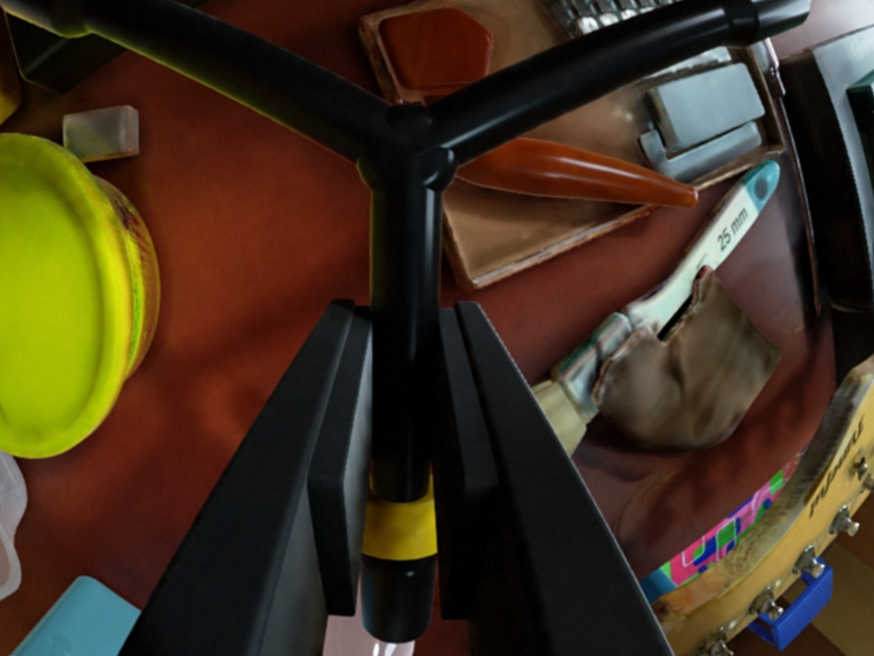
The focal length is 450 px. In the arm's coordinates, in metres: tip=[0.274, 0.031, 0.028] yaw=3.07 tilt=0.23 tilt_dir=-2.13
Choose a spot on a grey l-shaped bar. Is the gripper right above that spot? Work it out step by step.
Grey l-shaped bar: pixel (699, 164)
Spot straight below the gripper: (380, 304)
Gap right in the image ≈ 0.121 m
Gap up in the image ≈ 0.056 m
Image right, in the arm's axes = (cos(yaw), sin(yaw)) = (cos(3.07), sin(3.07)) = (-0.997, 0.072)
Image up, in the arm's axes = (-sin(yaw), cos(yaw)) = (-0.072, -0.997)
Move = gap right × image right + gap up × image up = 0.121 × (-0.997, 0.072) + 0.056 × (-0.072, -0.997) = (-0.125, -0.047) m
Goal = tip + move = (0.274, 0.031) + (-0.125, -0.047) = (0.149, -0.016) m
Length of the move = √((-0.125)² + (-0.047)²) = 0.134 m
Lined up (within 0.02 m)? 0.134 ≥ 0.02, so no
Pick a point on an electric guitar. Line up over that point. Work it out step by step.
Electric guitar: pixel (839, 461)
Spot straight below the gripper: (380, 304)
Gap right in the image ≈ 0.165 m
Gap up in the image ≈ -0.049 m
Image right, in the arm's axes = (cos(yaw), sin(yaw)) = (cos(3.07), sin(3.07)) = (-0.997, 0.072)
Image up, in the arm's axes = (-sin(yaw), cos(yaw)) = (-0.072, -0.997)
Move = gap right × image right + gap up × image up = 0.165 × (-0.997, 0.072) + (-0.049) × (-0.072, -0.997) = (-0.161, 0.061) m
Goal = tip + move = (0.274, 0.031) + (-0.161, 0.061) = (0.113, 0.092) m
Length of the move = √((-0.161)² + 0.061²) = 0.172 m
Lined up to begin with (within 0.02 m)? 0.172 ≥ 0.02, so no
